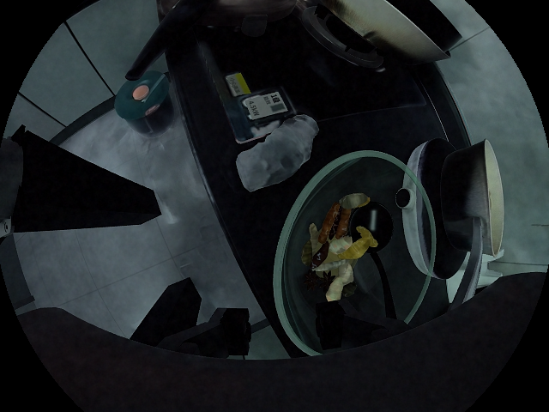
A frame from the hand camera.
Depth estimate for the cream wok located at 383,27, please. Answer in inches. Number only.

6.1

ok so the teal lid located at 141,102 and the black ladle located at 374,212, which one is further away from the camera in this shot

teal lid

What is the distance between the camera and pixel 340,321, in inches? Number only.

2.6

